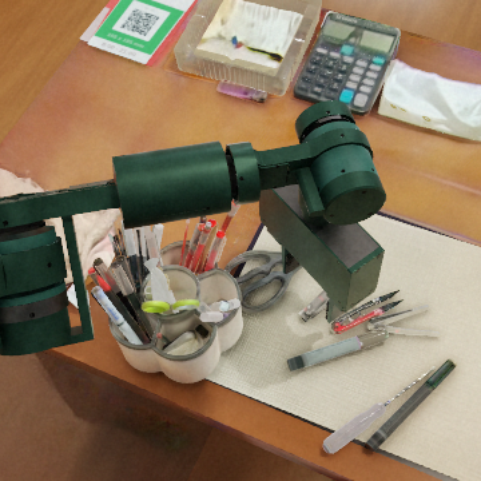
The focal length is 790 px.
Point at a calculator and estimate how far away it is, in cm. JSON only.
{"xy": [337, 56], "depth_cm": 118.6}
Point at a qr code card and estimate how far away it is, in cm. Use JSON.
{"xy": [139, 24], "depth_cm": 127.0}
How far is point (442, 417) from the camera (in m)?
0.914
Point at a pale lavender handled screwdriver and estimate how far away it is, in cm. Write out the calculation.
Position in the image: (340, 438)
Edge pixels: (324, 450), (434, 367)
Size in pixels = √((434 - 324)² + (450 - 367)²) = 138 px
Physical size ≈ 16.7 cm
Distance = focal length · physical size / size in pixels = 790 · 16.7 / 138 = 95.6 cm
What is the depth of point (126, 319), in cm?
90.7
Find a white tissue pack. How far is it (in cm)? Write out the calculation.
Position in the image: (434, 103)
Edge pixels: (430, 127), (446, 77)
Size in pixels = √((446 - 430)² + (127 - 77)²) = 52 px
Physical size ≈ 7.4 cm
Distance = focal length · physical size / size in pixels = 790 · 7.4 / 52 = 112.4 cm
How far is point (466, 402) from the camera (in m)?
0.922
